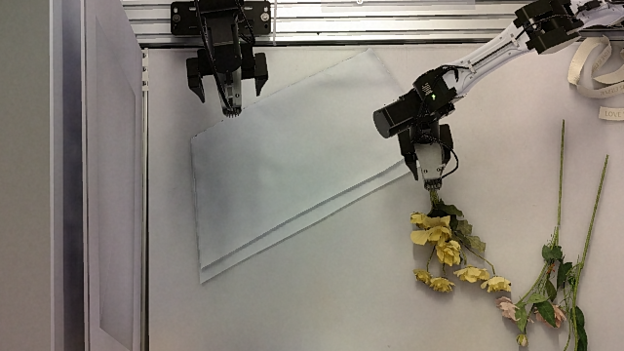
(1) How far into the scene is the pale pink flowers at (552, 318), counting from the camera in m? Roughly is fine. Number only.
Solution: 3.8
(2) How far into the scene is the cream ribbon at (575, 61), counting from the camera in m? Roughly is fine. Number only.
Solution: 3.9
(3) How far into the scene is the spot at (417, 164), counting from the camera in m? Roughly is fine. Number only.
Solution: 3.9
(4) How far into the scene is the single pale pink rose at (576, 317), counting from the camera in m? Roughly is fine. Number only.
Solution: 3.9
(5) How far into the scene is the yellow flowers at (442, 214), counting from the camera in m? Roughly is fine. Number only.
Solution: 3.9
